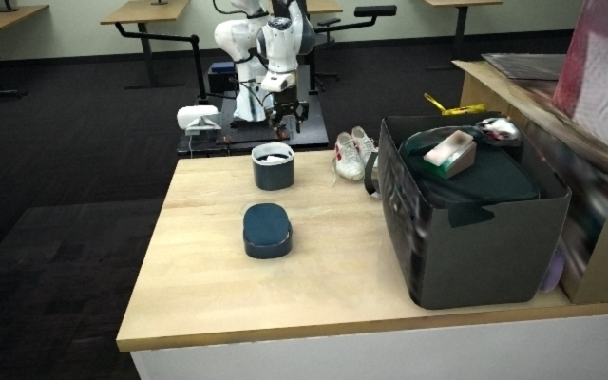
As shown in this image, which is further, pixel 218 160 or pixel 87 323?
pixel 87 323

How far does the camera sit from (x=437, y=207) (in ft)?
2.854

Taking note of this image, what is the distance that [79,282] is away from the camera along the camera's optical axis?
2.320m

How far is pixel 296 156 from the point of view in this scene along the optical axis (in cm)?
161.6

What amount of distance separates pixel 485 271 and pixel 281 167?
2.249 feet

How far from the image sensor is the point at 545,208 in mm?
856

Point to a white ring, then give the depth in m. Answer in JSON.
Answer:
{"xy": [285, 150], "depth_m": 1.478}

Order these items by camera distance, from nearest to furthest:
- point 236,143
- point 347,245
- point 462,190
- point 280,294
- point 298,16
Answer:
point 462,190, point 280,294, point 347,245, point 298,16, point 236,143

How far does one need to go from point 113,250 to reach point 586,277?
2337 millimetres

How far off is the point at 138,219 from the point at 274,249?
75.27 inches

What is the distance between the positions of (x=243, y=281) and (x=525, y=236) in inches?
25.18

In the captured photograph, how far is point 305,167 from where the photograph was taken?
60.75 inches

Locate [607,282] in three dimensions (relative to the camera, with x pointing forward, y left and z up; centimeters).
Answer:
(95.4, -65.8, -20.1)

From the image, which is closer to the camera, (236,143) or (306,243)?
(306,243)

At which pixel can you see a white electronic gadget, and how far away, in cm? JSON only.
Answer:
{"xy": [191, 114], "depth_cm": 183.8}

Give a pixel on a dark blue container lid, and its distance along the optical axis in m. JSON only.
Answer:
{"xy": [259, 231], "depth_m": 1.122}

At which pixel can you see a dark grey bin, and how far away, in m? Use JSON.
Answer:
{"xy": [485, 234], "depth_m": 0.887}

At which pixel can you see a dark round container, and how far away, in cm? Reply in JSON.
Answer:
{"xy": [276, 173], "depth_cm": 138.8}

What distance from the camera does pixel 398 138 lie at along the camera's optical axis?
116.0cm

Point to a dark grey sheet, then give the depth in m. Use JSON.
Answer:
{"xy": [522, 71], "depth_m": 1.312}

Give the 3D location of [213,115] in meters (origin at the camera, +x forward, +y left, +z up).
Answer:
(1.771, 0.365, 0.300)

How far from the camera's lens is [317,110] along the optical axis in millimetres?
2027

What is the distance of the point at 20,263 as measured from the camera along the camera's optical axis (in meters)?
2.462
